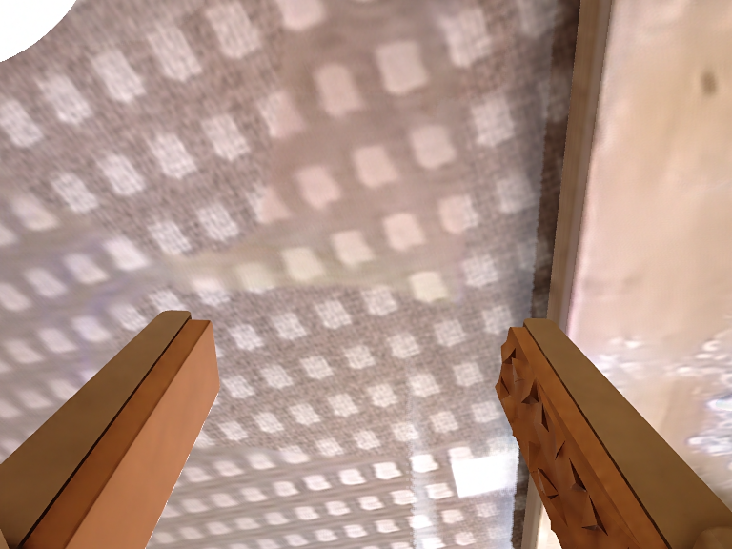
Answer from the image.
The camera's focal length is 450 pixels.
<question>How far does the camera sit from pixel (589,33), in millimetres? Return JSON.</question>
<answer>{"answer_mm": 111}</answer>
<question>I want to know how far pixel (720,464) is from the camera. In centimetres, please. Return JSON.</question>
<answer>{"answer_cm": 18.1}</answer>
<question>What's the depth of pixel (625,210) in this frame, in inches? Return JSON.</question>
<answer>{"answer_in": 4.9}</answer>
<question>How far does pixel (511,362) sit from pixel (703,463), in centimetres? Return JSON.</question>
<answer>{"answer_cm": 17.9}</answer>
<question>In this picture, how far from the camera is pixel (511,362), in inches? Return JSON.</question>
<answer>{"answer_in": 2.4}</answer>
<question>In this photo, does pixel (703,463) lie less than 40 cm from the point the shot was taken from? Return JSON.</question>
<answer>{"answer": true}</answer>
